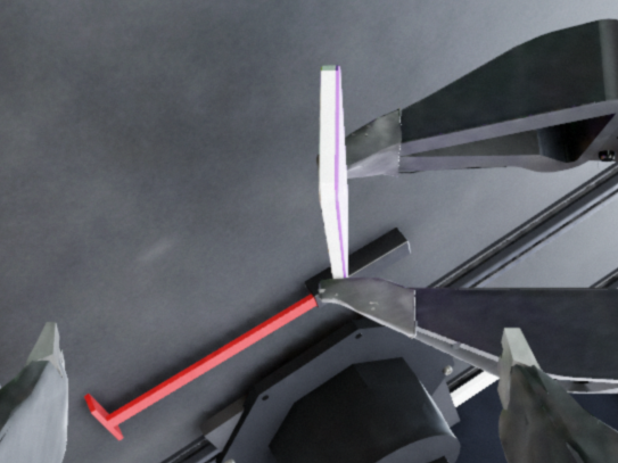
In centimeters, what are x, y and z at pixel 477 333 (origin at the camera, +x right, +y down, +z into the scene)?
(3.8, 2.3, 18.6)

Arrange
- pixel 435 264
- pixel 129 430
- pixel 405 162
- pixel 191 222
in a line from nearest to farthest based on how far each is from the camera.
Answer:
pixel 405 162
pixel 191 222
pixel 129 430
pixel 435 264

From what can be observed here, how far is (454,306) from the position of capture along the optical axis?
190 millimetres

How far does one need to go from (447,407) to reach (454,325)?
61.3 centimetres

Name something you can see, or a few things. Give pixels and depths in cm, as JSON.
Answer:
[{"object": "gf card", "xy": [331, 193], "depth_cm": 14.4}, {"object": "red stick", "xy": [179, 381], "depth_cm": 53.8}]

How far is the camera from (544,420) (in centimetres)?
9.9

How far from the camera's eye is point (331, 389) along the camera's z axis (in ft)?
2.004

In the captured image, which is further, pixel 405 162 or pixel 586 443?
pixel 405 162

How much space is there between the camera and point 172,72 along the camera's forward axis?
39.2 cm

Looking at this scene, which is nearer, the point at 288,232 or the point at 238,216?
the point at 238,216

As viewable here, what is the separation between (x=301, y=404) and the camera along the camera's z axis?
611 millimetres

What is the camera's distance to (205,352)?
556 mm

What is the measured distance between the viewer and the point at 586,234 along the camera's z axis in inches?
28.38

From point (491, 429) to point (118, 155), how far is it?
532 millimetres

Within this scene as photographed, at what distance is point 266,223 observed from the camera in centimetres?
50.0

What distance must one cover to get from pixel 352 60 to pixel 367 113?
0.042 meters

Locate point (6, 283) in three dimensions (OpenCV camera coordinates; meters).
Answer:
(-0.158, 0.027, 0.427)

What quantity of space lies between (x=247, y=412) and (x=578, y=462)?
51.7cm
